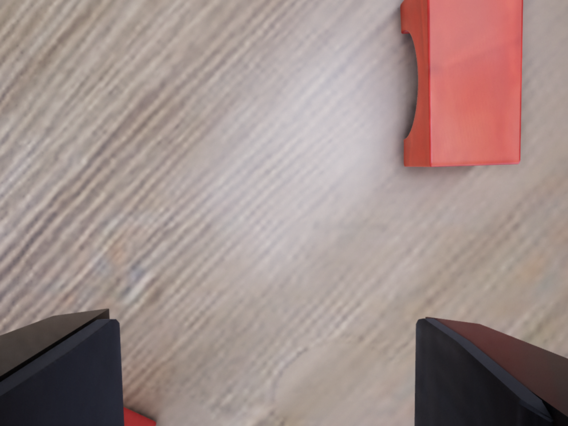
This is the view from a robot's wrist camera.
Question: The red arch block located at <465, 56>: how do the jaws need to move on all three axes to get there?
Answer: 58 millimeters right; 71 millimeters up; 60 millimeters forward

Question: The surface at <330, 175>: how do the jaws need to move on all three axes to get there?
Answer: 20 millimeters right; 34 millimeters up; 91 millimeters forward

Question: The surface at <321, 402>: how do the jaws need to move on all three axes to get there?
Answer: 18 millimeters right; 60 millimeters down; 92 millimeters forward

